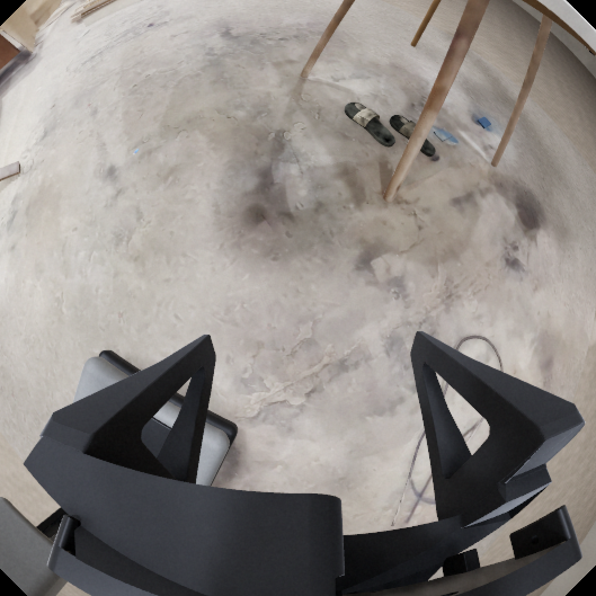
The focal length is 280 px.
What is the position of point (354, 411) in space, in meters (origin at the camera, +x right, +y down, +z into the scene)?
(0.183, 0.369, 0.833)

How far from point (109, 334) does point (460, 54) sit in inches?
49.98

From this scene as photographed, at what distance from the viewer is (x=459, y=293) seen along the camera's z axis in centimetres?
91.4

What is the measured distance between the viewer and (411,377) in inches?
33.95

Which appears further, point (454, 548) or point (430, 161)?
point (430, 161)

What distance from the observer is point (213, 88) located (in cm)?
93.4

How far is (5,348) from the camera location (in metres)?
0.719

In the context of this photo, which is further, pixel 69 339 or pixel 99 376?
pixel 69 339

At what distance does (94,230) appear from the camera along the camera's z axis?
32.36 inches

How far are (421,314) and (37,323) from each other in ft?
4.843

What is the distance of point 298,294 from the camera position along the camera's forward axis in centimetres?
86.1

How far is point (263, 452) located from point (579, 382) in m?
1.744

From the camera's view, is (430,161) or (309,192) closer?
(309,192)

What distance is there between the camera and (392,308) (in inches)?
34.78

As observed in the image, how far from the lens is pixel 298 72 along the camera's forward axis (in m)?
0.980

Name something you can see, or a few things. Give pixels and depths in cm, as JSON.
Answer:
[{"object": "flat bar", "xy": [9, 170], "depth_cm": 75.0}]

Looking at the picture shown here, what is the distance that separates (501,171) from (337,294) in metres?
1.103

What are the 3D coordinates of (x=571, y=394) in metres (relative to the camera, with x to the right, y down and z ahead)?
(1.527, 0.541, 0.931)
